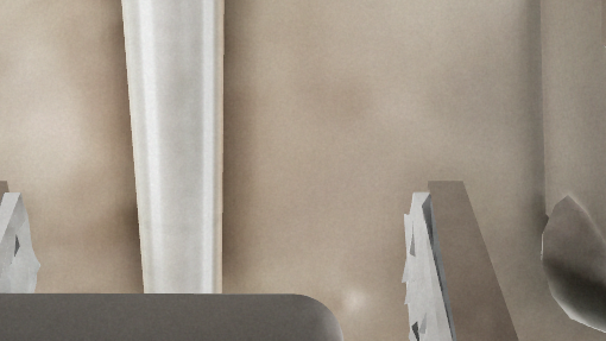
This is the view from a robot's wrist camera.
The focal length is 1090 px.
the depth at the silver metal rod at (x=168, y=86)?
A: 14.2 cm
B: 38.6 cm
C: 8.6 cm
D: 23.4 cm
A: 14.2 cm
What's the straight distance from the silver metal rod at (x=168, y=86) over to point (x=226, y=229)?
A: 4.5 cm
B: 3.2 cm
B: 3.2 cm
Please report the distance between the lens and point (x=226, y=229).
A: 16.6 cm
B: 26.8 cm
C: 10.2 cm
A: 16.6 cm
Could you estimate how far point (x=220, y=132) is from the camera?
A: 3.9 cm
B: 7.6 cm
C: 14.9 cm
C: 14.9 cm
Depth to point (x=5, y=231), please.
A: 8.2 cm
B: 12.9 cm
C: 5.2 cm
B: 12.9 cm
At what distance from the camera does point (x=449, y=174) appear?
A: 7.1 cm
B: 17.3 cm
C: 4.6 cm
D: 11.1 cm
B: 17.3 cm
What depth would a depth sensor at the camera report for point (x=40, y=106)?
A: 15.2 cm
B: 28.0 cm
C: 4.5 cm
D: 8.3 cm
A: 15.2 cm
